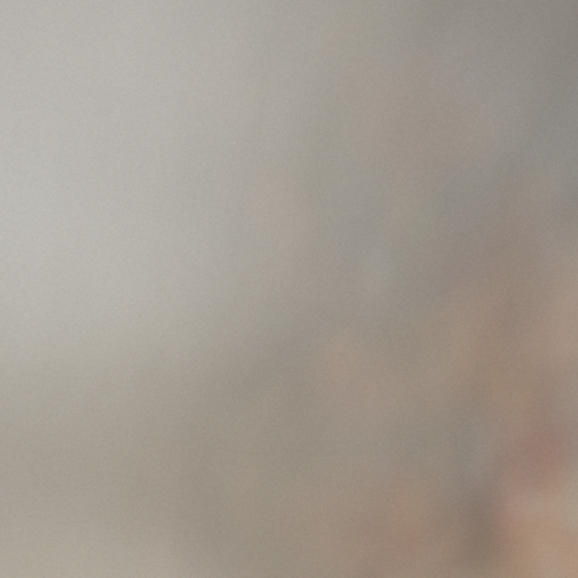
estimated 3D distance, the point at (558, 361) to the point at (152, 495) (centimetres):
30.4
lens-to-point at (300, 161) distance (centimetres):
41.2
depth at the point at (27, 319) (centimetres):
38.4
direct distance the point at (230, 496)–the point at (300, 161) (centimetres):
22.9
